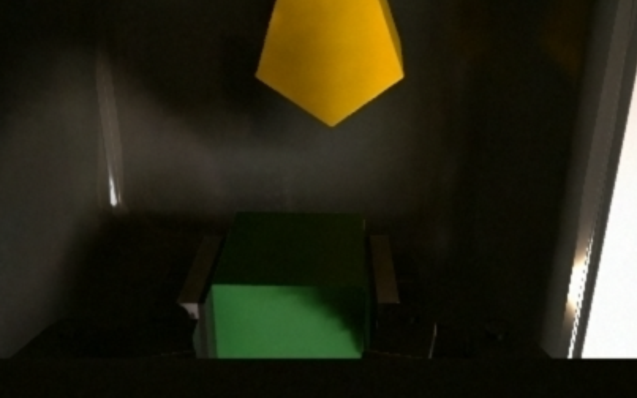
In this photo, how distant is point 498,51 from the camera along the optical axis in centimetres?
21.5

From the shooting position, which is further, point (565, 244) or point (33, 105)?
point (33, 105)

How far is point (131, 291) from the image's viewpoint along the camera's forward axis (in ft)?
0.86

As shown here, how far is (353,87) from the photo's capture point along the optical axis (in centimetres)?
19.9

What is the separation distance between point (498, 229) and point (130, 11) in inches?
5.28

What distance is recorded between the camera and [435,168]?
0.25 metres

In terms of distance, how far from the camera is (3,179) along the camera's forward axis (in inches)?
8.42

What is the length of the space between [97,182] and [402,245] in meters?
0.11

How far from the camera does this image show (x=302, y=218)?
0.21m

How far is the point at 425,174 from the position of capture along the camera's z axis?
0.828ft

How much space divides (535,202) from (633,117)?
0.114ft

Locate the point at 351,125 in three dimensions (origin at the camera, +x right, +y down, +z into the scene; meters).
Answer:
(0.011, -0.025, 0.247)

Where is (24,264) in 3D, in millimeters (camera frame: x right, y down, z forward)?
(-90, 20, 228)

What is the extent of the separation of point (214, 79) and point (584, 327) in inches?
5.37

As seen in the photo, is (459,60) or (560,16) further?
(459,60)

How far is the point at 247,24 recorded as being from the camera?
23.4cm
